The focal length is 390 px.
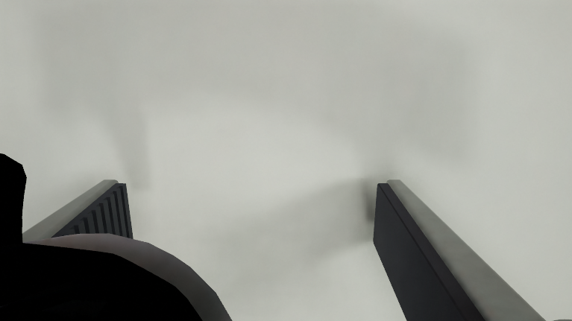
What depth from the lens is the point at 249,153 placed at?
0.134m

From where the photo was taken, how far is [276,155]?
5.21 inches

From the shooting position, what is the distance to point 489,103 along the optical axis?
11.9 centimetres

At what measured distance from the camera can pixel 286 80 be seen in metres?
0.129

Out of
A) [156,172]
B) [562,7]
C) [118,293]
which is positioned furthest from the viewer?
[156,172]

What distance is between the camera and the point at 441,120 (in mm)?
122

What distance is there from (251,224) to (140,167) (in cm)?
4.6

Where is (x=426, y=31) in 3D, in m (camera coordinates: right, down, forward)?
(0.044, -0.040, 0.120)

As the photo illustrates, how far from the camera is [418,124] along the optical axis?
0.405 feet

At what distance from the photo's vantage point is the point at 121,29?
5.43 inches

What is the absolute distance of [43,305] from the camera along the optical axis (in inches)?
0.60

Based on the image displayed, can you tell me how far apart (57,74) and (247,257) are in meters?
0.098

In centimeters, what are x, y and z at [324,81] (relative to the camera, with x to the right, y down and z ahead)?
(1.2, -2.6, 12.7)

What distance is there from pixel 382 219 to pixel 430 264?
0.117ft

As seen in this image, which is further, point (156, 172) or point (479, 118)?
point (156, 172)

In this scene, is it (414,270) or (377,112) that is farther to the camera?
(377,112)

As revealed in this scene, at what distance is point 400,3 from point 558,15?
46 millimetres

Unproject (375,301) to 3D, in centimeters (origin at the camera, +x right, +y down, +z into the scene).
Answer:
(3.0, 4.8, 13.1)

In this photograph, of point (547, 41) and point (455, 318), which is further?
point (547, 41)

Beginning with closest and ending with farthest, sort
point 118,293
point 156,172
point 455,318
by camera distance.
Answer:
point 118,293
point 455,318
point 156,172

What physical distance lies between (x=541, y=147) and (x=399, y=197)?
0.168 ft

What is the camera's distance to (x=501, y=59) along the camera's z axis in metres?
0.117

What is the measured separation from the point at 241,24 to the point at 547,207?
11.3 centimetres
